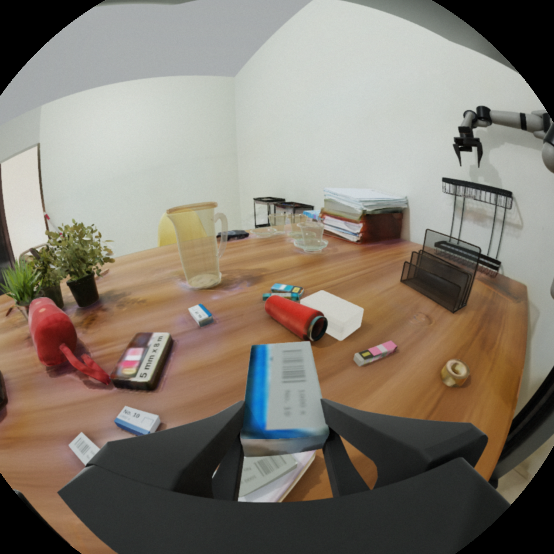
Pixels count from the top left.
Tell me how far it is between the surface at (323, 425) and the potted artificial plant at (83, 298).
About 62.1 cm.
The potted artificial plant at (83, 298) and the red cylinder at (296, 322): which is further from the camera?
The potted artificial plant.
What's the camera depth reading for the black mesh letter sorter at (432, 266)?
About 45.1 cm.
